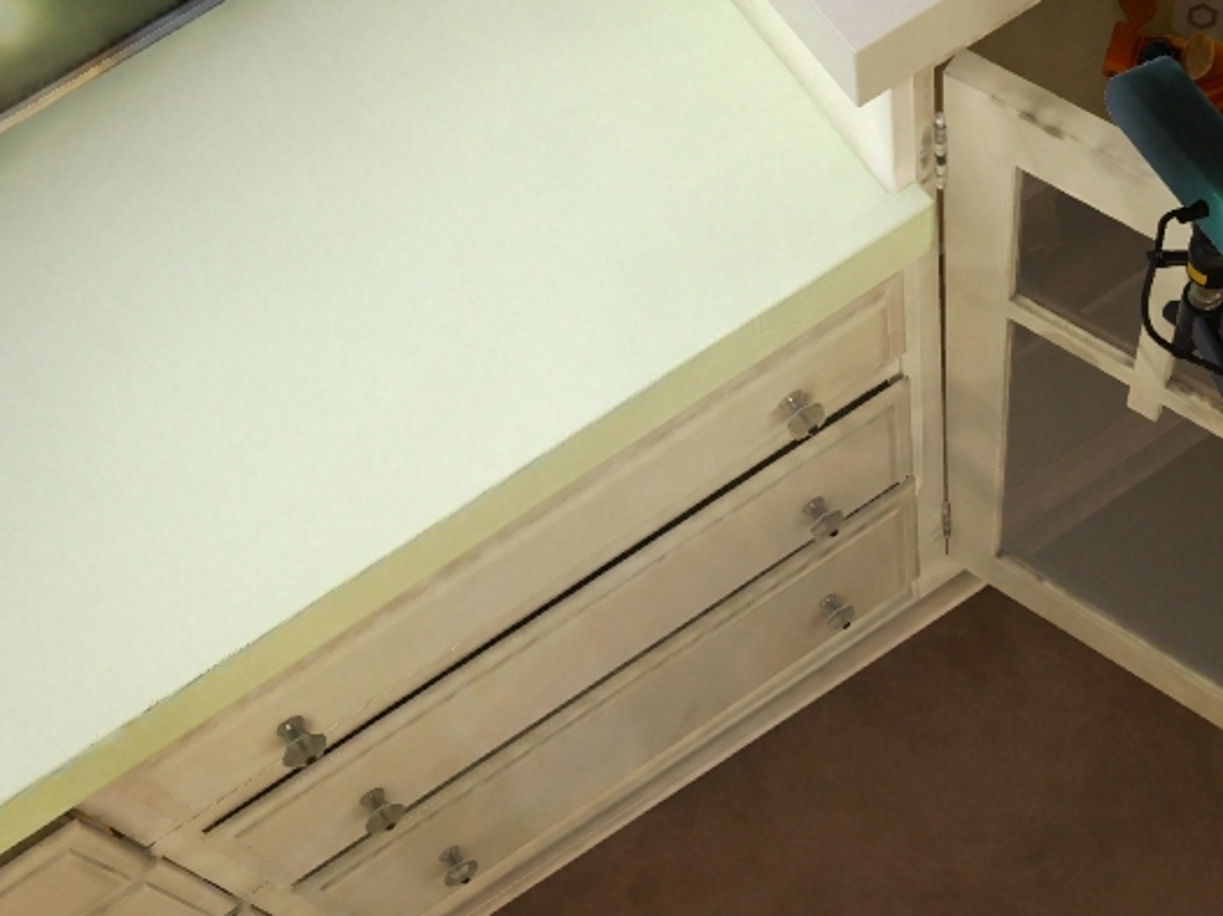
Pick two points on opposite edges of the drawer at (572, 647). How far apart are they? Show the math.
Real size ~ 64.7 cm
Opposite edges: (242, 865), (910, 424)
Apparent size = sqrt((910 - 242)**2 + (865 - 424)**2) = 800 px
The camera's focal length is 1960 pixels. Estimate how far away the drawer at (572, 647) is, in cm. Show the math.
Depth = focal length * real size / apparent size = 1960 * 64.7 / 800 = 158.5 cm
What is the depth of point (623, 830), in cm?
206.8
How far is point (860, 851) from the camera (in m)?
2.04
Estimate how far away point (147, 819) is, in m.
1.43
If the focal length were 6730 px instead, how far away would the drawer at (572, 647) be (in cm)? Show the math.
Depth = focal length * real size / apparent size = 6730 * 64.7 / 800 = 544.3 cm
